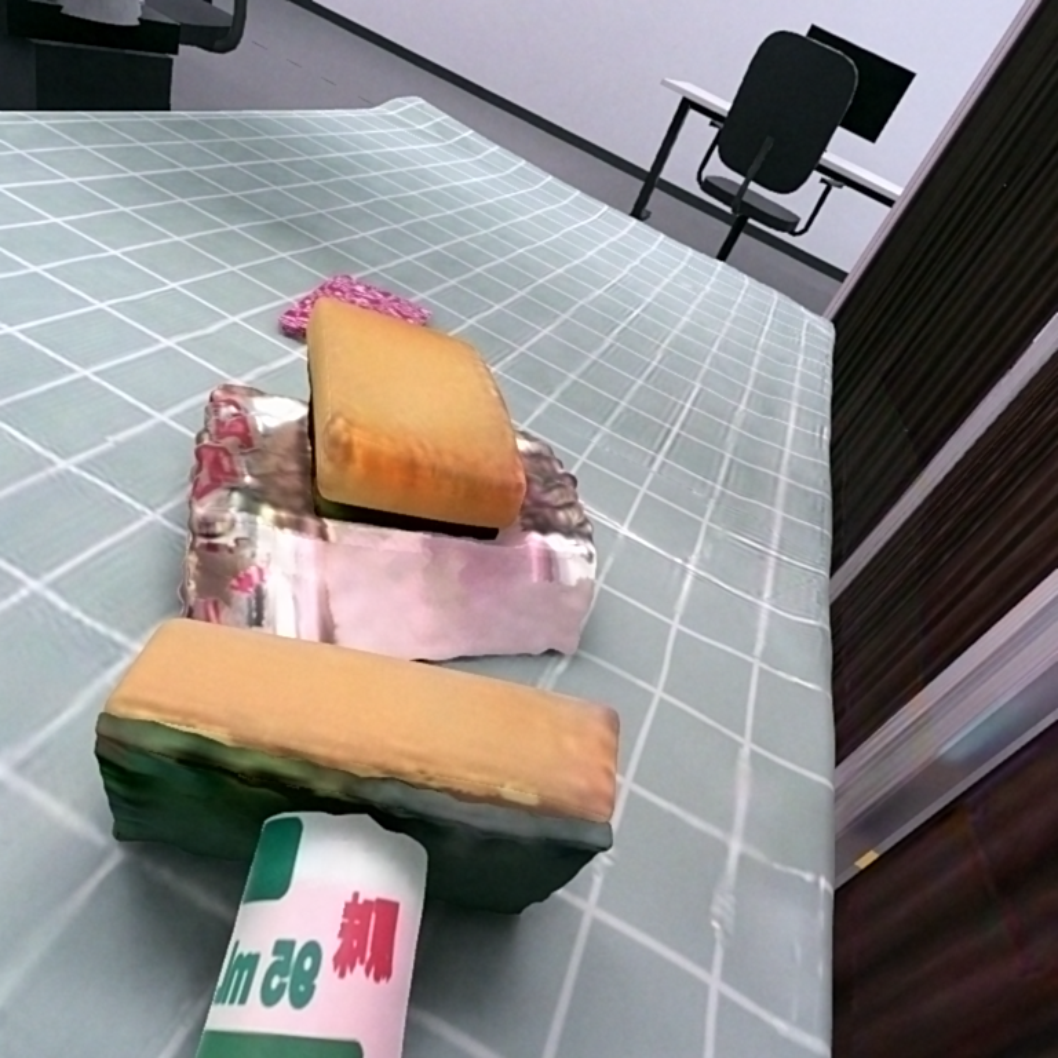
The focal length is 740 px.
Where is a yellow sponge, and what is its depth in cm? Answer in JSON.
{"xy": [407, 408], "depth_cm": 25.5}
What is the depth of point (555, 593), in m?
0.272
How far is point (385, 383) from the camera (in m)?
0.260
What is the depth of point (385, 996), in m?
0.140
